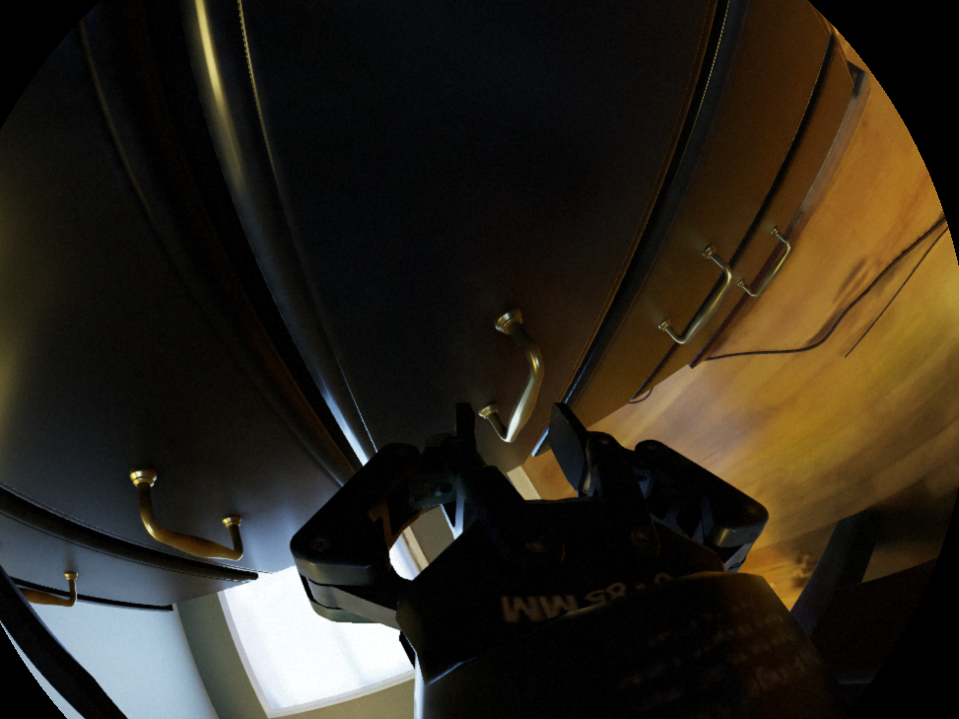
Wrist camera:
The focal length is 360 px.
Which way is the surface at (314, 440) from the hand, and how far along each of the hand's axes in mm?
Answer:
Left 103 mm, down 18 mm, forward 11 mm
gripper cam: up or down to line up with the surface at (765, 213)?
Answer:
Up
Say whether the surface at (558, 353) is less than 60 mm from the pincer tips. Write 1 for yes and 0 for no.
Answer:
0
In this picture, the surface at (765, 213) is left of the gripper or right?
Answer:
Right
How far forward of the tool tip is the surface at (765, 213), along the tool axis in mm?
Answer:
~121 mm
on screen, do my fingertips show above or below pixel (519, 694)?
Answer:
Above
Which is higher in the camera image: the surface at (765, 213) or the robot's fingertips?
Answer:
The surface at (765, 213)
